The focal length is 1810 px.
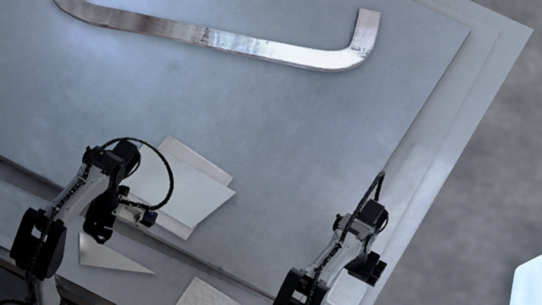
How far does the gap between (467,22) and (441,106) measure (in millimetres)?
276

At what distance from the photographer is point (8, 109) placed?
4.34 metres

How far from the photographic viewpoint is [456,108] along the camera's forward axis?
14.635ft

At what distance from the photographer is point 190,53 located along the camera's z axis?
447.0 cm

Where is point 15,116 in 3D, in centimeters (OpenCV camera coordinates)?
(-61.0, -8.6, 432.9)

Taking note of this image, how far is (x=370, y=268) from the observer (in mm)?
4020

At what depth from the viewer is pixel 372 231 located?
152.78 inches

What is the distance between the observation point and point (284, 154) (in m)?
4.33

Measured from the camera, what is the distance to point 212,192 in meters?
4.24

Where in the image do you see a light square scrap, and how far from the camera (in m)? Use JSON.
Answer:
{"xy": [183, 155], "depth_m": 4.299}

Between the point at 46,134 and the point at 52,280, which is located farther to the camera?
the point at 46,134

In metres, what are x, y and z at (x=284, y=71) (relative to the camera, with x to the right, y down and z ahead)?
(0.032, -0.199, 4.462)

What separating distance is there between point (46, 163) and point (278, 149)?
21.71 inches

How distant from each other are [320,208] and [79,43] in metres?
0.74

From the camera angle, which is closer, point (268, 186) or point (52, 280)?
point (52, 280)

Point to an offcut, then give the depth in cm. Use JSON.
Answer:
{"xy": [91, 257], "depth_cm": 414.9}

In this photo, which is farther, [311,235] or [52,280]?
[311,235]

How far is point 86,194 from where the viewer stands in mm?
3734

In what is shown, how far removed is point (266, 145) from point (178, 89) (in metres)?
0.26
